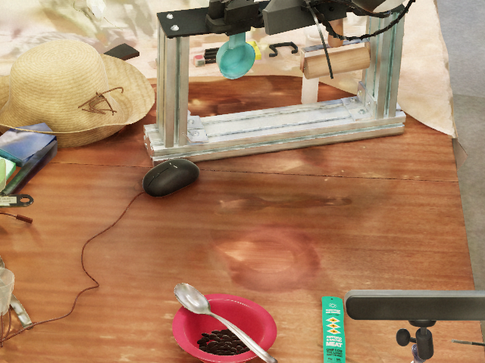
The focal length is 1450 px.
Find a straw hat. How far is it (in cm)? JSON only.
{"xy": [33, 85], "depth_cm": 254.9}
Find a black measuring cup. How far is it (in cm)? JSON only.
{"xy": [6, 202], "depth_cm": 234.2}
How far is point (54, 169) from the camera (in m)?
2.524
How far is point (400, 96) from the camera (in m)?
2.754
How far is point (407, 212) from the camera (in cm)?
246.0
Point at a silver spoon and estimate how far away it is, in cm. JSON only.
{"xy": [195, 299], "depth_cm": 217.6}
